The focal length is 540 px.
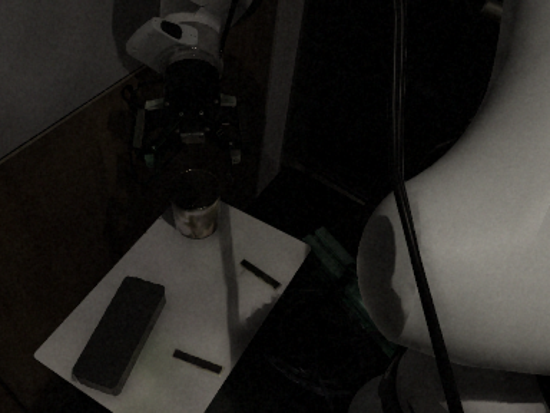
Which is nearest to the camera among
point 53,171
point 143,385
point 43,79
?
point 143,385

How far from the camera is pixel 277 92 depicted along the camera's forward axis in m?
1.538

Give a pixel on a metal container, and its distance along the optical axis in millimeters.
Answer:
(188, 191), 720 millimeters

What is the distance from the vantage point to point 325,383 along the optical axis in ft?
2.074

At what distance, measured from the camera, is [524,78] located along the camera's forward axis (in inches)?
11.95

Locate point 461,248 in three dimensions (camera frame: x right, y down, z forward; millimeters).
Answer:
(93, 21, 274)

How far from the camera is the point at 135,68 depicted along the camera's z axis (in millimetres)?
962

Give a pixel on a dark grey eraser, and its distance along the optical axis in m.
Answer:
(113,337), 0.589 m

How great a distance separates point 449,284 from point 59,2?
0.694 metres

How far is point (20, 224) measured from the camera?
0.930m

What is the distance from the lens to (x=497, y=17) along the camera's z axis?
1155 millimetres

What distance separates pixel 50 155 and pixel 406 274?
0.772m

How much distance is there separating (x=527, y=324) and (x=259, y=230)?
1.565 ft

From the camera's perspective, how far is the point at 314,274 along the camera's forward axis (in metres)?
0.732

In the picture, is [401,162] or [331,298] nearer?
[401,162]

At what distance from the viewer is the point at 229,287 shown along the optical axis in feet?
2.197

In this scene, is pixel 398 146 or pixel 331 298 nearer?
pixel 398 146

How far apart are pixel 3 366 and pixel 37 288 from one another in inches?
7.75

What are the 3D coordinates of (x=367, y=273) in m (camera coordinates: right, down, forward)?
(0.052, 0.037, 0.306)
